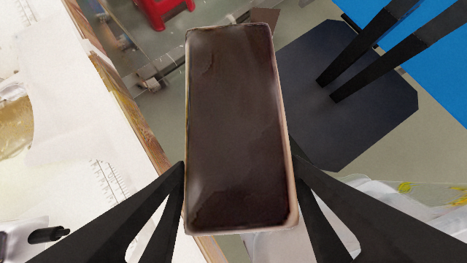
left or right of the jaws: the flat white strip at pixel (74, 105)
Left

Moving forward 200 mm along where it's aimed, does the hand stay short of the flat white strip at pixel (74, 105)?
No

